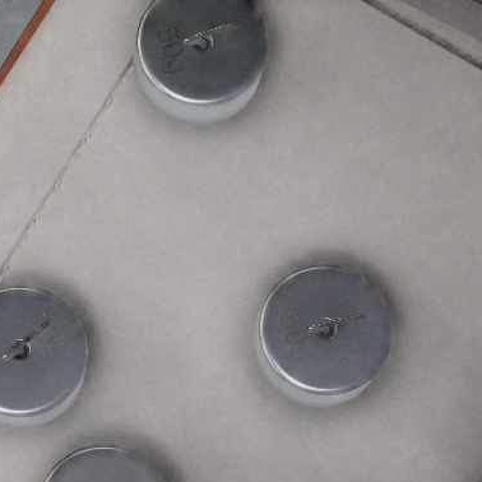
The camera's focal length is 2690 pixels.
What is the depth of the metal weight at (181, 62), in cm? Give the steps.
Actual size ~ 2.5 cm
Opposite edges: (132, 62), (264, 62)
Size in the image = 264 - 132 = 132 px
Depth = focal length * actual size / size in the image = 2690 * 2.5 / 132 = 50.9 cm
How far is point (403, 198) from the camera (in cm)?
51.0
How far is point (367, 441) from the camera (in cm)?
50.1
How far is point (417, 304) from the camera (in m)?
0.51
